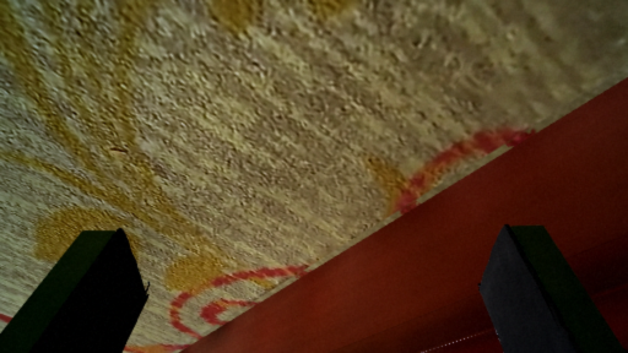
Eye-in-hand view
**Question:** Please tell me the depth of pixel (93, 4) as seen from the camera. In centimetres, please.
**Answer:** 16.1

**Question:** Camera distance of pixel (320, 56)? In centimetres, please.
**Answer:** 16.7

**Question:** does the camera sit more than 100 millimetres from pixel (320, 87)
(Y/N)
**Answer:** Y.

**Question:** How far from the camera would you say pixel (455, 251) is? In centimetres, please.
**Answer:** 18.1

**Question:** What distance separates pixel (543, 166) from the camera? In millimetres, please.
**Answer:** 168

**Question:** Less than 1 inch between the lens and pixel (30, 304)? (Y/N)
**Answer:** N.

